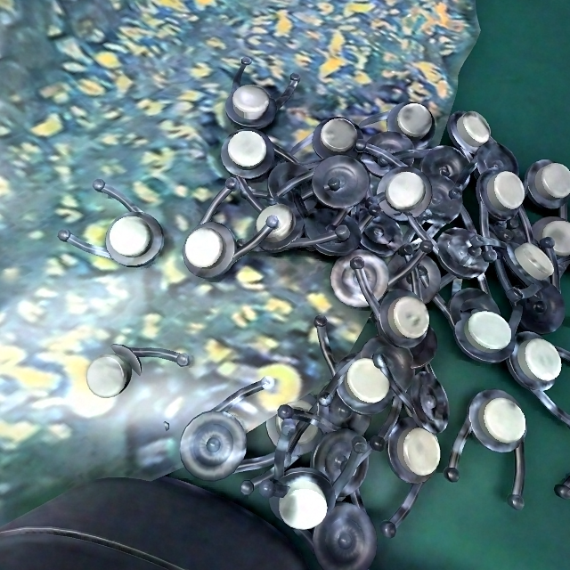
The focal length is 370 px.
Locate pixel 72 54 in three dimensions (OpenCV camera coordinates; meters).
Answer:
(-0.071, -0.077, 0.126)

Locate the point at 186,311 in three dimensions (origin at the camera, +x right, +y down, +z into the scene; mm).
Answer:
(-29, 8, 109)

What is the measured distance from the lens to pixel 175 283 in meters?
0.11

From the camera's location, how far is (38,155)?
4.77 inches

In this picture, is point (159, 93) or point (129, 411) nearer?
point (129, 411)

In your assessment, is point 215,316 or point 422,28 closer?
point 215,316

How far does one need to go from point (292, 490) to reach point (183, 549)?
3.0 centimetres

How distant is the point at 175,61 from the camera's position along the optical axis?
0.427ft

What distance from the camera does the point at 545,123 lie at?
0.14 meters

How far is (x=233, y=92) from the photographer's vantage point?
0.407 feet

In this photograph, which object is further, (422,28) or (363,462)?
(422,28)

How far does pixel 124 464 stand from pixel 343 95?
13.1cm

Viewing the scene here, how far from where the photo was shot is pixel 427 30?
13.9 centimetres

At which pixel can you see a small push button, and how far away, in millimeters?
[202, 258], 105 millimeters

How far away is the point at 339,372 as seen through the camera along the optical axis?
100 mm

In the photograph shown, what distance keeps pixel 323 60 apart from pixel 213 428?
0.415 feet

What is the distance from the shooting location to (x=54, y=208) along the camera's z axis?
0.386 ft

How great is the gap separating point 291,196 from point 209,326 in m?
0.05
